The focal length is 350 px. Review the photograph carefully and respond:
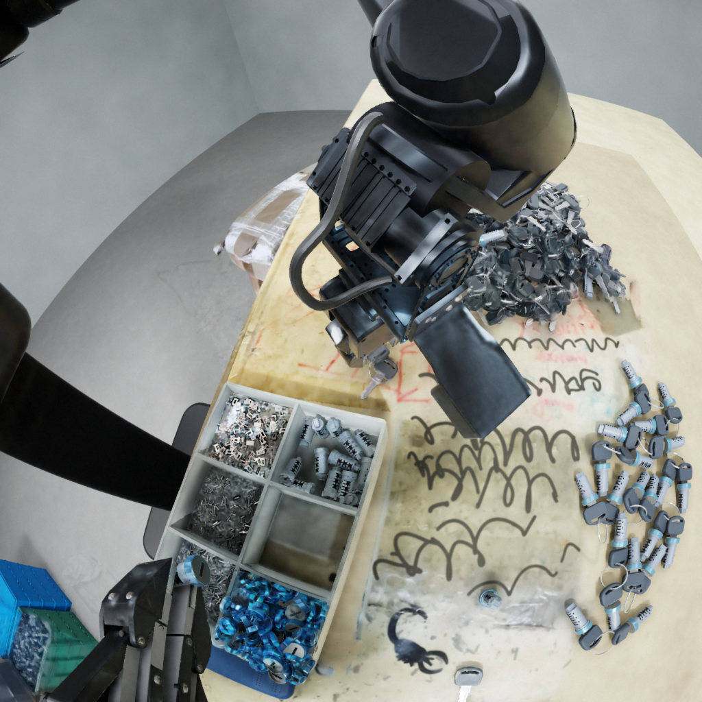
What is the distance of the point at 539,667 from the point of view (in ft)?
0.615

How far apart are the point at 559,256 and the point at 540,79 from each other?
340mm

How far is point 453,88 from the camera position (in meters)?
0.095

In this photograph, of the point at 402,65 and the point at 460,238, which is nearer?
the point at 402,65

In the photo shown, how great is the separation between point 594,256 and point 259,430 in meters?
0.478

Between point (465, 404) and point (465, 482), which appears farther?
point (465, 482)

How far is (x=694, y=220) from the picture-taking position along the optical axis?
43.2cm

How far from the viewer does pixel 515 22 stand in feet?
0.241

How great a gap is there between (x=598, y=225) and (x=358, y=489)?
547 millimetres

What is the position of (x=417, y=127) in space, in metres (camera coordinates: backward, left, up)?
(-0.141, -0.032, 0.108)

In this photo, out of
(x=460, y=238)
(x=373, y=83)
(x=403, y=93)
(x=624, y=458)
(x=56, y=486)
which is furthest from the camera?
(x=56, y=486)

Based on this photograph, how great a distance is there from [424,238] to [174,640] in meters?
0.226

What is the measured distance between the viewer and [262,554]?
28.7cm

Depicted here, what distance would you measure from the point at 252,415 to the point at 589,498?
34.4cm

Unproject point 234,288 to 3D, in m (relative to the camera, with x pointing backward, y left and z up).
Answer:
(-1.700, 0.604, 0.320)

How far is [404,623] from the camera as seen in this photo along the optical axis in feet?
0.784

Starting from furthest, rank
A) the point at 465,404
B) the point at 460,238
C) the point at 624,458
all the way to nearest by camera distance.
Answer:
the point at 624,458, the point at 465,404, the point at 460,238

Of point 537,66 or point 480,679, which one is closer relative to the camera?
point 537,66

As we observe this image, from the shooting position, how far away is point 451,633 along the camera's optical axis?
226mm

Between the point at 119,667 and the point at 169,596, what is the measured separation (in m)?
0.050

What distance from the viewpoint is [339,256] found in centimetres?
23.2

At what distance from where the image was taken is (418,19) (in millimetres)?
88

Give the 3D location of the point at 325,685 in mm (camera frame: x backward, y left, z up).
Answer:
(-212, 23, -308)
